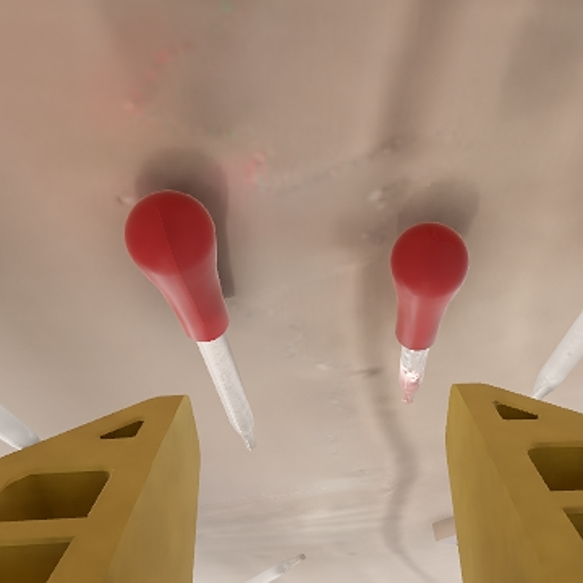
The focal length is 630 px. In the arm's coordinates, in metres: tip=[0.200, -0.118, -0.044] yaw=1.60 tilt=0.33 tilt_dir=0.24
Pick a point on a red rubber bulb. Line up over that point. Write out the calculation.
Red rubber bulb: at (418, 253)
Where the gripper would land: (299, 199)
Gap right in the image ≈ 0.021 m
Gap up in the image ≈ -0.005 m
Image right, in the arm's axes = (cos(yaw), sin(yaw)) = (cos(1.60), sin(1.60)) = (-0.029, 1.000)
Image up, in the arm's axes = (-sin(yaw), cos(yaw)) = (-1.000, -0.029)
Move = gap right × image right + gap up × image up = 0.021 × (-0.029, 1.000) + (-0.005) × (-1.000, -0.029) = (0.004, 0.021) m
Target = tip + move = (0.200, -0.118) + (0.004, 0.021) = (0.204, -0.097) m
Length of the move = √(0.004² + 0.021²) = 0.021 m
Lined up already (within 0.02 m)? 0.021 ≥ 0.02, so no
